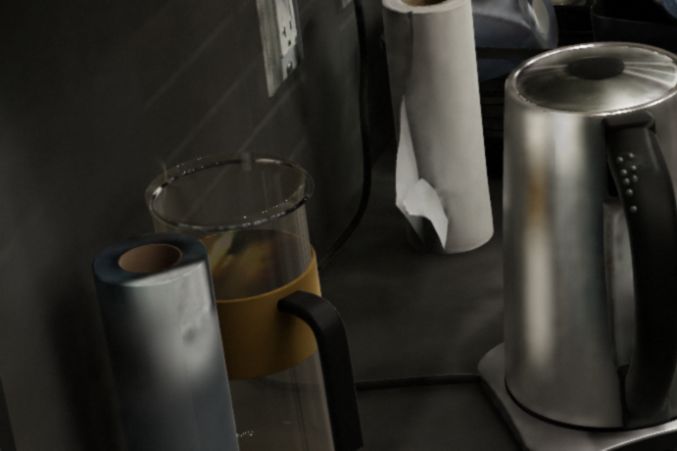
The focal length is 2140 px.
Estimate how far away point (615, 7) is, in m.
1.736
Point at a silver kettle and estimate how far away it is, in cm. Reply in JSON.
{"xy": [592, 225], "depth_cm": 134.0}
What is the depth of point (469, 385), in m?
1.495
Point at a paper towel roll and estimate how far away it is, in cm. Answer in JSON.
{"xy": [437, 125], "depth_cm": 162.8}
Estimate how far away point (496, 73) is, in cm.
178.0
